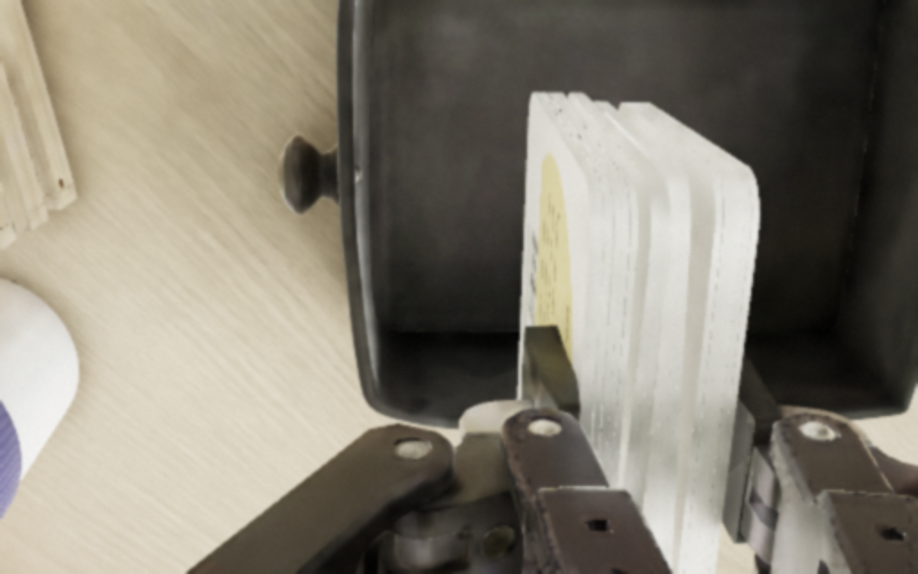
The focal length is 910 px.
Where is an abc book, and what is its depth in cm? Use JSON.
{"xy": [707, 182], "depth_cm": 13.6}
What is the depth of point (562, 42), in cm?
29.0
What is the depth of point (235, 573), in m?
0.10
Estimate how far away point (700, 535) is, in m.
0.15
